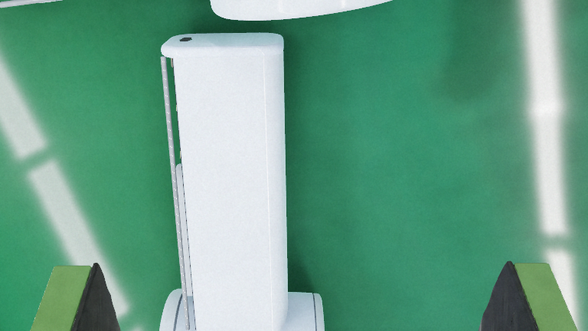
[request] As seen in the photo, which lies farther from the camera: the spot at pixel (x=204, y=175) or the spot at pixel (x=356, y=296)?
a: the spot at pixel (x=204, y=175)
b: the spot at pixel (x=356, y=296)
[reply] b
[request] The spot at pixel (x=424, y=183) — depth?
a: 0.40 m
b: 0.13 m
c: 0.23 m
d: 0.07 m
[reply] c
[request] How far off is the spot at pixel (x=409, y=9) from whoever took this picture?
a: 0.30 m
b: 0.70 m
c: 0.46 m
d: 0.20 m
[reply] d
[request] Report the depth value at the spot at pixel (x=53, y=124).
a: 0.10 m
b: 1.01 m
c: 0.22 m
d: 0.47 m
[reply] c
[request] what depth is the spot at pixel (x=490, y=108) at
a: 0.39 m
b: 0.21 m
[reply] b
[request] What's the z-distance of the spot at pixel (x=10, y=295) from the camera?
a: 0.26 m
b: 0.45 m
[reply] a
